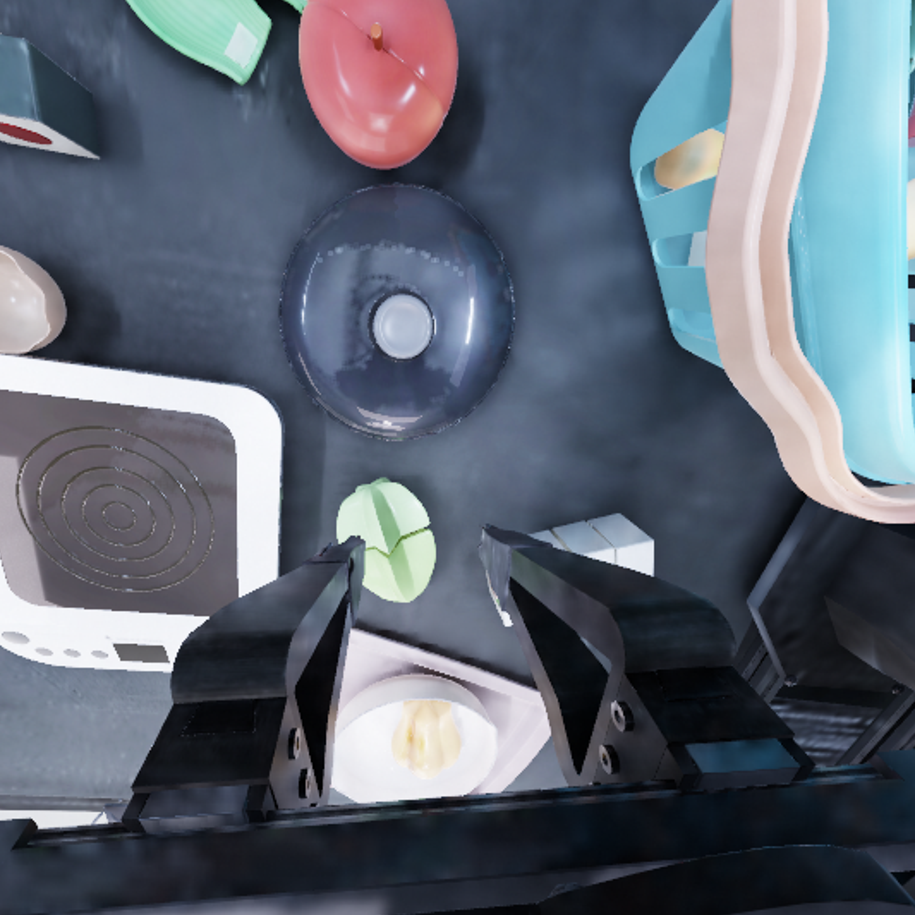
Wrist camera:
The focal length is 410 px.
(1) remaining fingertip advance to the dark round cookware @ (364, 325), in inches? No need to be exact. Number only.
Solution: 3
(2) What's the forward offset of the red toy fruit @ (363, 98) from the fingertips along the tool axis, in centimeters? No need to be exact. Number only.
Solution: 7
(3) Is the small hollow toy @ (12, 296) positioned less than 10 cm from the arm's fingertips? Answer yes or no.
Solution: No.
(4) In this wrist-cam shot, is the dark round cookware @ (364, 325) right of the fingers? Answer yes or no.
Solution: No.
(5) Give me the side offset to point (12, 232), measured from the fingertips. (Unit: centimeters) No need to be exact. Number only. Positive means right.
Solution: -17
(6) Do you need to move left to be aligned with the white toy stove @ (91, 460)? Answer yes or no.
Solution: Yes.
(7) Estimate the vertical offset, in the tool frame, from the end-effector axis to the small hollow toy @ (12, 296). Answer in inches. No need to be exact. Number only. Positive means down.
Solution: -3
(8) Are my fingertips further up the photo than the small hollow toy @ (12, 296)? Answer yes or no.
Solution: No.
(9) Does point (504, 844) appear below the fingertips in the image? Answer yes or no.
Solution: Yes.
